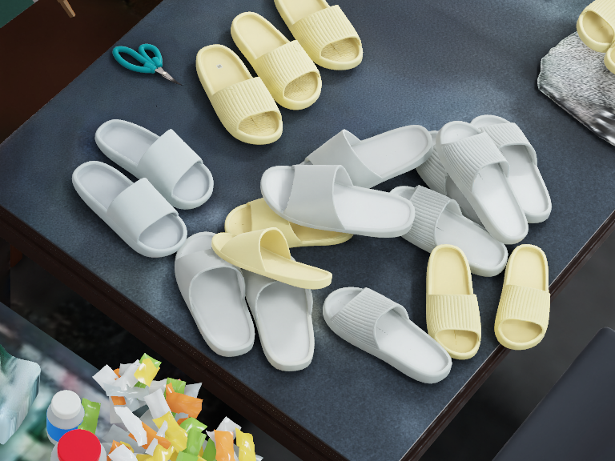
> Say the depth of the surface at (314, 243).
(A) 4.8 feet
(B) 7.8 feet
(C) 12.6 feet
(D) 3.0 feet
(C) 12.6 feet
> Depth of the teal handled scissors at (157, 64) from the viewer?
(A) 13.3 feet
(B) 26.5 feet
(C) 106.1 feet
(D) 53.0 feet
(A) 13.3 feet
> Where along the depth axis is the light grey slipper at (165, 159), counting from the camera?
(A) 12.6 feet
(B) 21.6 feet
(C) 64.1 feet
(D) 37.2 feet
(A) 12.6 feet
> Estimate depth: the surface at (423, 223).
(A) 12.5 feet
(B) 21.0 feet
(A) 12.5 feet
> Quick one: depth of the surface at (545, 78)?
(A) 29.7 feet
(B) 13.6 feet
(B) 13.6 feet
